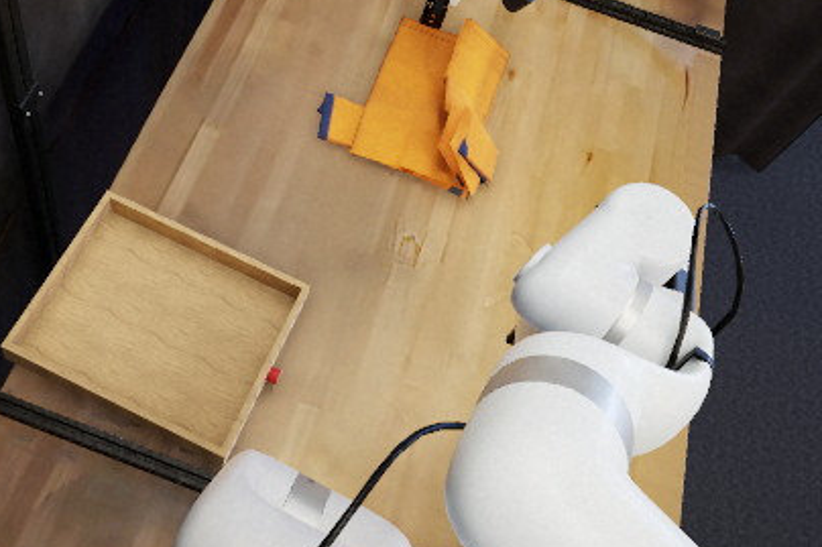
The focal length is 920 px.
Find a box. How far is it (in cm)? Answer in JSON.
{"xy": [163, 304], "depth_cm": 110.3}
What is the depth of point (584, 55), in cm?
141.3
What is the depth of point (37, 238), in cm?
151.0
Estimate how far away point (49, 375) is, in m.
1.022
